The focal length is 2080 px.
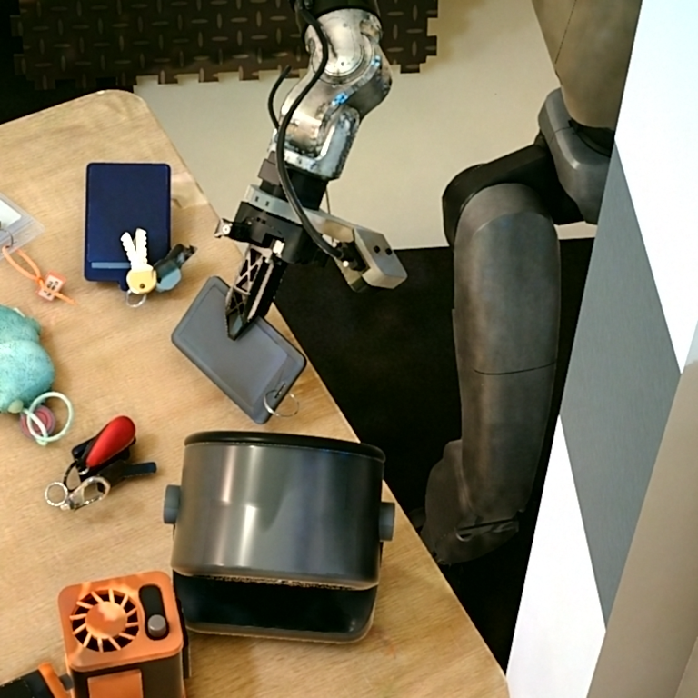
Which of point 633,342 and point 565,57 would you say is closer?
point 633,342

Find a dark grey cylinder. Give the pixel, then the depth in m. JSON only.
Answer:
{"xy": [245, 530], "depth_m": 1.415}

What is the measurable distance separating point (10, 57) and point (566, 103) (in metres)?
1.33

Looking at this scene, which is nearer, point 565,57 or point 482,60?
point 565,57

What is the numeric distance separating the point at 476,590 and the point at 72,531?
3.069 ft

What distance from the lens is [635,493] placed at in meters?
1.08

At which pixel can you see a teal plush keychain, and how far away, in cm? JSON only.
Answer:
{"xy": [28, 381], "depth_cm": 163.3}

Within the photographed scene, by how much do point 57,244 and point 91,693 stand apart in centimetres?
45.3

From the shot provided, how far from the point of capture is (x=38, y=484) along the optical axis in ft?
5.30

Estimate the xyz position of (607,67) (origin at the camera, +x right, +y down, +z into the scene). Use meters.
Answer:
(0.210, -0.228, 1.690)

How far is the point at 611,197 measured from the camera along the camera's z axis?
1.07 m

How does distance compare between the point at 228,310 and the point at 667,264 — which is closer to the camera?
the point at 667,264

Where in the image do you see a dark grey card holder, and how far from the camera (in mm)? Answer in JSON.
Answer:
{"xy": [264, 370], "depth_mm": 1622}

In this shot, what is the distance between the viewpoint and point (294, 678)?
1.52 metres

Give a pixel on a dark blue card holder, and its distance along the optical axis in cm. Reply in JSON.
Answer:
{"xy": [123, 252], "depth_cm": 172.3}

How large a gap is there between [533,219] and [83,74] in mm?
1157

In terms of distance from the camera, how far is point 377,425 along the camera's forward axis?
257.3cm

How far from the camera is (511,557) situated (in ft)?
8.10

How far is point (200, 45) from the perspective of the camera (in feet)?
9.40

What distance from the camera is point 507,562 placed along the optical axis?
246.6 cm

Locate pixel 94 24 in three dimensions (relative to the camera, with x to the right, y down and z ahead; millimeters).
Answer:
(-345, -442, 2832)
